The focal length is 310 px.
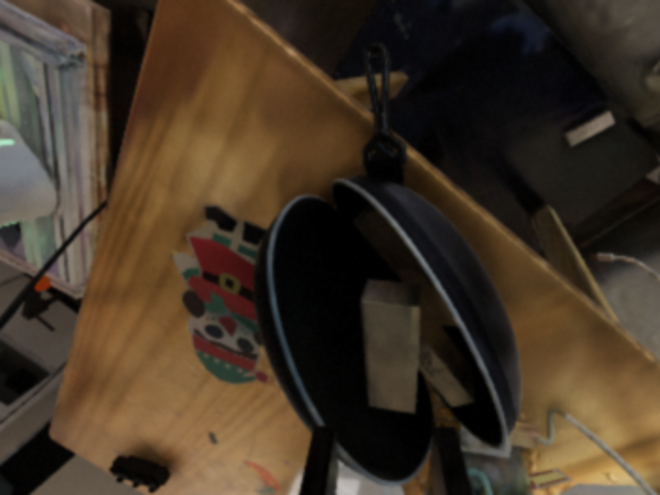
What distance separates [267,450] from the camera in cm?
32.6

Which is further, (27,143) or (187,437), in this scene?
(27,143)

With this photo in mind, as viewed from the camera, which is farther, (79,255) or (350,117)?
(79,255)

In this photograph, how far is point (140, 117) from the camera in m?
0.186

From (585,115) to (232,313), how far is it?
2.210ft

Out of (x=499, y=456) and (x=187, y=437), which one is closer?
(x=499, y=456)

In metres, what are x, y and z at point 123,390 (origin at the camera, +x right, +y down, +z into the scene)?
(-0.200, 0.144, 0.359)

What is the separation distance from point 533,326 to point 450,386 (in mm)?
58

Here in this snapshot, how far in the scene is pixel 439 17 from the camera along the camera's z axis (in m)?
0.514

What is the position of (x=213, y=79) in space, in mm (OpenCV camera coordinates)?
(-54, -83, 159)

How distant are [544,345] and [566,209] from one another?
0.586 meters

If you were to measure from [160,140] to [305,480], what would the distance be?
18.2 cm

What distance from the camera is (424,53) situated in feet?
1.804

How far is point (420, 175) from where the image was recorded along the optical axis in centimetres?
14.3

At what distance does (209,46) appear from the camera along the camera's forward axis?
0.498 feet

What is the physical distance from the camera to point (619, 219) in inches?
26.27

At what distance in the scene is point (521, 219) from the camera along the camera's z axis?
2.040 feet
